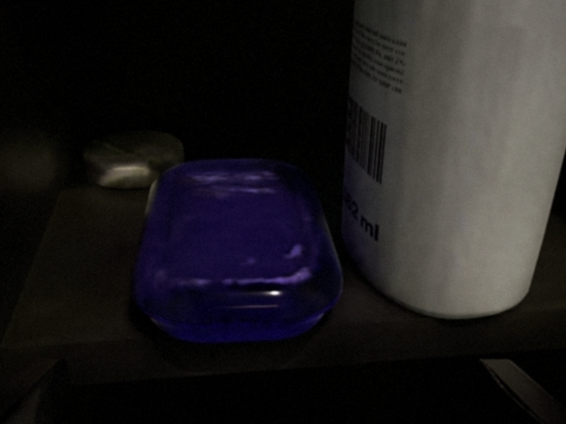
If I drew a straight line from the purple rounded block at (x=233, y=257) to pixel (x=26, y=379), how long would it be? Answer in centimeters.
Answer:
Around 9.6 cm.
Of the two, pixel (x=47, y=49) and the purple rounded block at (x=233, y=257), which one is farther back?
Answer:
Pixel (x=47, y=49).
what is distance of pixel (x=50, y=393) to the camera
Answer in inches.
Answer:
Around 4.5 in.
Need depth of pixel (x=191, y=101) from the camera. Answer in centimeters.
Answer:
Around 36.5 cm.
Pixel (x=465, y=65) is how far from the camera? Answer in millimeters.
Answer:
Around 170 mm.
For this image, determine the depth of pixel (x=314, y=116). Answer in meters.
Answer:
Around 0.380 m.
